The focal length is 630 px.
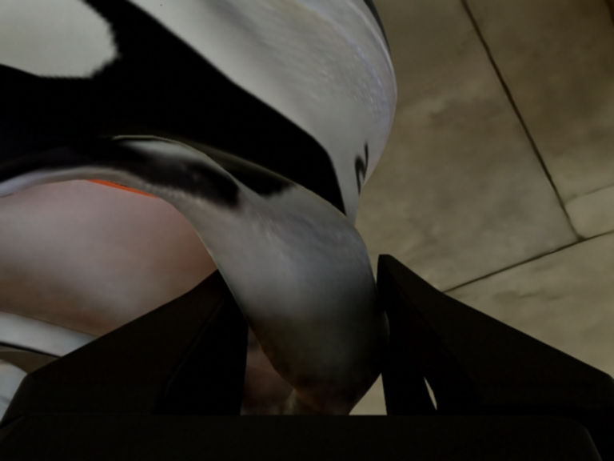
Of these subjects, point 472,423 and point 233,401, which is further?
point 233,401

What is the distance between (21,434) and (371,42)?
12.7 centimetres

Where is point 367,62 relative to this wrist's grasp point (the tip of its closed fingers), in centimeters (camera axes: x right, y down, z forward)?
(1.4, -5.4, 0.7)

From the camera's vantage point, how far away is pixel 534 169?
1.823 ft

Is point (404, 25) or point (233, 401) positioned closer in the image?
point (233, 401)

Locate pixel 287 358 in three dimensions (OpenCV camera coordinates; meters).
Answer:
(-0.004, 0.024, 0.117)

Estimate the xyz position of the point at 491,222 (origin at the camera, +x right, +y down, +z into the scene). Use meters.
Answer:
(0.176, -0.008, 0.604)

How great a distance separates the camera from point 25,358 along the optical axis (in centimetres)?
47.3

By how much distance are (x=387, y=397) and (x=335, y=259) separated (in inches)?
1.50

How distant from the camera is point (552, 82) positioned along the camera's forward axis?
0.490 metres

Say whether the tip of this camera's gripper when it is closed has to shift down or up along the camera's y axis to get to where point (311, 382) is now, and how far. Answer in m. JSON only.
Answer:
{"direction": "down", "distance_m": 0.018}

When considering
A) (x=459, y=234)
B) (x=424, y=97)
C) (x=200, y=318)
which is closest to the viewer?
(x=200, y=318)

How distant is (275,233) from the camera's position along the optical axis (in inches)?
4.54

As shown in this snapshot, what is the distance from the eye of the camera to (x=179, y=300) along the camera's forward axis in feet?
0.367

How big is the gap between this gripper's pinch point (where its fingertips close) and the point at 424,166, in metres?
0.416

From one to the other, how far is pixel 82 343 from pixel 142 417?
0.086 metres

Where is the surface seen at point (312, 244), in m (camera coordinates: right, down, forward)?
(0.001, 0.003, 0.118)

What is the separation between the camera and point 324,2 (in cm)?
15.4

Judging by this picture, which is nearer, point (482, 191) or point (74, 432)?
point (74, 432)

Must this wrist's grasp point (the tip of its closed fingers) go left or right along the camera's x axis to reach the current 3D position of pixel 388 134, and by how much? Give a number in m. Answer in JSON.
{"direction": "right", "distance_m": 0.022}

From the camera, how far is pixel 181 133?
124mm

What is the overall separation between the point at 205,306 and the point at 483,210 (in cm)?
51.8

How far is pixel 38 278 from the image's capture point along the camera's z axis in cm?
17.4

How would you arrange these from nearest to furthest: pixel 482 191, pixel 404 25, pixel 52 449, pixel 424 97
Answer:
pixel 52 449 → pixel 404 25 → pixel 424 97 → pixel 482 191

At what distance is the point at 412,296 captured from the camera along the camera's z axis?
0.115 m

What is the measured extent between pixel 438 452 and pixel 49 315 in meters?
0.127

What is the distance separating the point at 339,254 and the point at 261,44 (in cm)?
5.7
